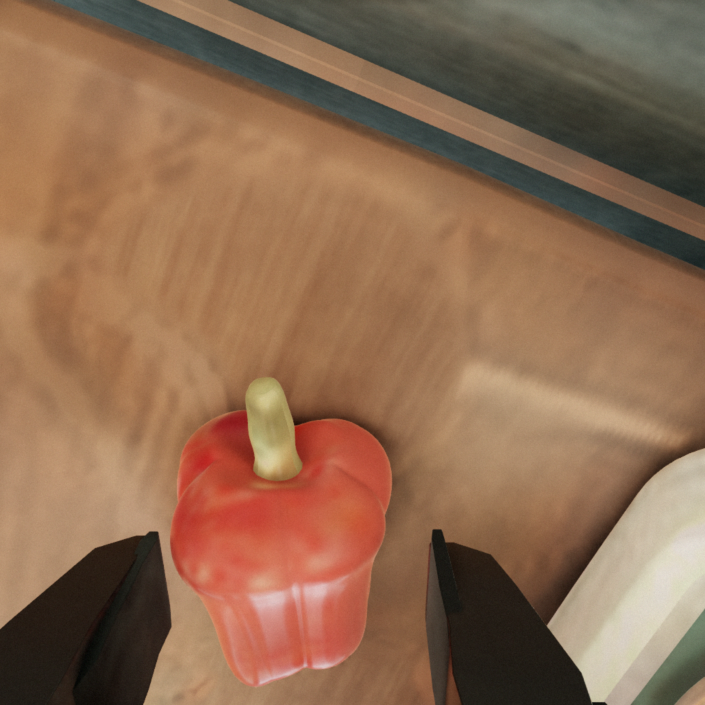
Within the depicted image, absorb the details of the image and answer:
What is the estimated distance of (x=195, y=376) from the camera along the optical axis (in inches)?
5.47

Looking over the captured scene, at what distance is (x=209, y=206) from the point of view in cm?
12.4

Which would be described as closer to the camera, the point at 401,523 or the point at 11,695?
the point at 11,695

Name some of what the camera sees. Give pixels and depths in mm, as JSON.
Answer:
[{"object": "red bell pepper", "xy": [313, 485], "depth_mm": 112}]

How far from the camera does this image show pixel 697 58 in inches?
4.64

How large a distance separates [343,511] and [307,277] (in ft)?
0.173

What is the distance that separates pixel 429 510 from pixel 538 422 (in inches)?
1.49

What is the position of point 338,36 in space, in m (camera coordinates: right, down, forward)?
(-0.004, -0.090, 0.162)

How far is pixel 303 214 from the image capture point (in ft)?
0.411

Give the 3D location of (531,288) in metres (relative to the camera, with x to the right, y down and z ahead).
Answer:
(0.042, -0.015, 0.132)

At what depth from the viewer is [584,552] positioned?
161 millimetres

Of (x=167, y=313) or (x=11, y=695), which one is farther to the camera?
(x=167, y=313)

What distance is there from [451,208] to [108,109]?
0.075m

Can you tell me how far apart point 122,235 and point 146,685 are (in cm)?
9.0

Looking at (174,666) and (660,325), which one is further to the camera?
(174,666)

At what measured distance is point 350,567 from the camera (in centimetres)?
10.9

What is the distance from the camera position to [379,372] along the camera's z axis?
0.140 metres

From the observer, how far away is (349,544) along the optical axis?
0.108 m
